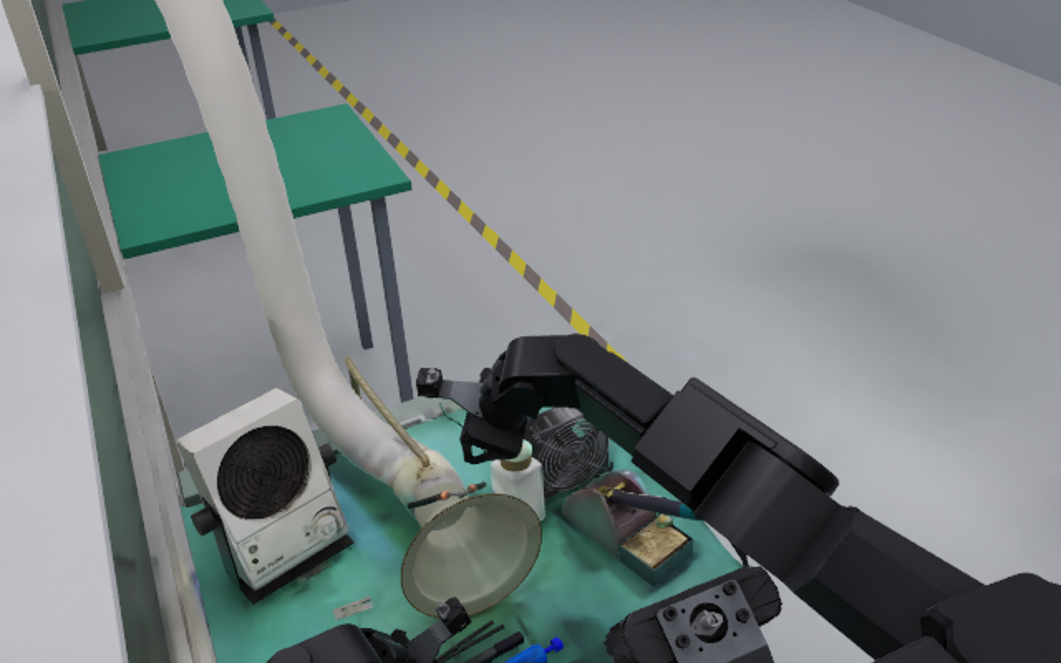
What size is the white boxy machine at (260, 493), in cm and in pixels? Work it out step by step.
Physical size ≈ 19.4 cm
Edge pixels: (198, 531), (333, 451)
Apparent size = sqrt((333 - 198)^2 + (531 - 451)^2) = 157 px
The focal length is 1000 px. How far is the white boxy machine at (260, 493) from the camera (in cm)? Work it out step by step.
Distance from the camera = focal length * physical size / apparent size = 1000 * 19.4 / 157 = 123.6 cm
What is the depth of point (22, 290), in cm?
111.1
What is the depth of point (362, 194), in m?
2.22
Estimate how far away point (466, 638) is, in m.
1.22
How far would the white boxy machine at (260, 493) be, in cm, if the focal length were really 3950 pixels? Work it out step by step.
Distance from the camera = focal length * physical size / apparent size = 3950 * 19.4 / 157 = 488.1 cm
